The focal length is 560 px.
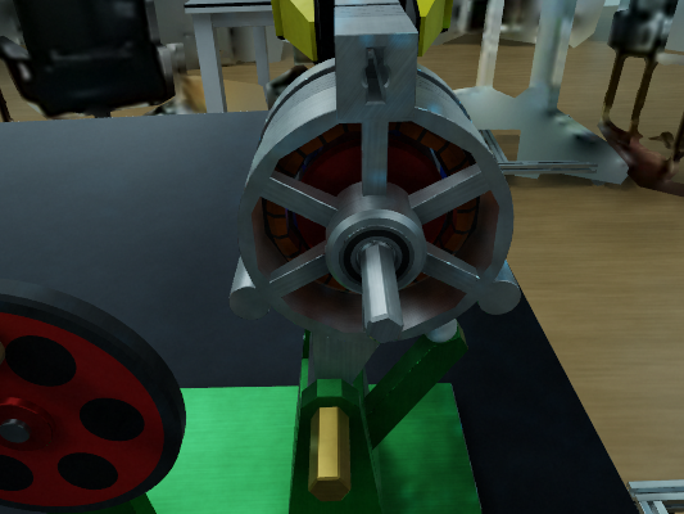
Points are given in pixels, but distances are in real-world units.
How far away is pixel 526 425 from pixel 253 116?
614 mm

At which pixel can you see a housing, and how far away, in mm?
(331, 334), 220 mm

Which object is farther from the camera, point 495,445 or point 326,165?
point 495,445

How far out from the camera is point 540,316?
1.607 metres

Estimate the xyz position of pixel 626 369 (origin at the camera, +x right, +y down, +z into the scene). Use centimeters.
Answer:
(71.1, 28.1, 143.0)

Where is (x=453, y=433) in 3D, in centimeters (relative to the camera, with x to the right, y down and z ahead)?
(6.3, 10.0, 32.2)

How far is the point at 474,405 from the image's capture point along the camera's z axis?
35.5 cm

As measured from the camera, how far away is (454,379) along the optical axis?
373 millimetres

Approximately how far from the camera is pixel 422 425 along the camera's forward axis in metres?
0.326

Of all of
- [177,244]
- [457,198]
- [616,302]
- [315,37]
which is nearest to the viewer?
[457,198]

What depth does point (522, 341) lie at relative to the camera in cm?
40.3

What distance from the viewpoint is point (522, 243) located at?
6.338ft

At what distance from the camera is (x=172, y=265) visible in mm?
494

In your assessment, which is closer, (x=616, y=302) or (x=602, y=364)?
(x=602, y=364)

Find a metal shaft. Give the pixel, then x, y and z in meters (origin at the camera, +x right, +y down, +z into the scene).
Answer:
(375, 282), at (0.010, 0.007, 0.167)

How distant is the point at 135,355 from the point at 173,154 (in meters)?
0.571

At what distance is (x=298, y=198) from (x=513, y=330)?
0.274 metres

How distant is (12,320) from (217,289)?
0.970 ft

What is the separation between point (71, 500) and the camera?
0.216 m
